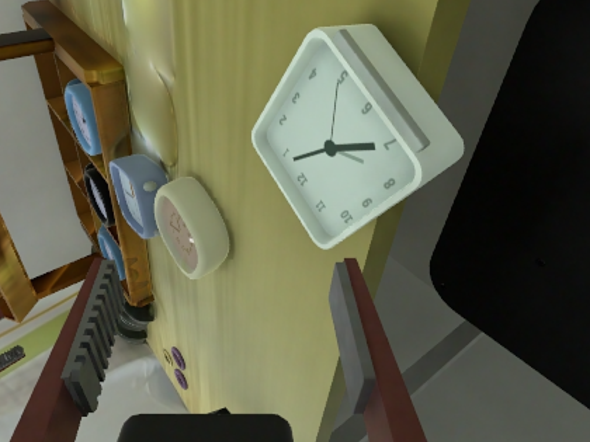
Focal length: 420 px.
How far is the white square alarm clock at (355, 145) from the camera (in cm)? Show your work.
Actual size ~ 7.9 cm
Endpoints: (294, 56), (396, 203)
Size in the image = sqrt((396 - 294)**2 + (203 - 56)**2) = 179 px
Depth = focal length * actual size / size in the image = 420 * 7.9 / 179 = 18.5 cm
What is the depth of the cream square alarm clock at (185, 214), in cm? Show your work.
Actual size ~ 9.3 cm
Endpoints: (169, 182), (213, 270)
Size in the image = sqrt((213 - 169)**2 + (270 - 182)**2) = 98 px
Depth = focal length * actual size / size in the image = 420 * 9.3 / 98 = 39.9 cm
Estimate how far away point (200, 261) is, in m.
0.39
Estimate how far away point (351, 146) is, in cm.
19.3
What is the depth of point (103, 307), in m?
0.12
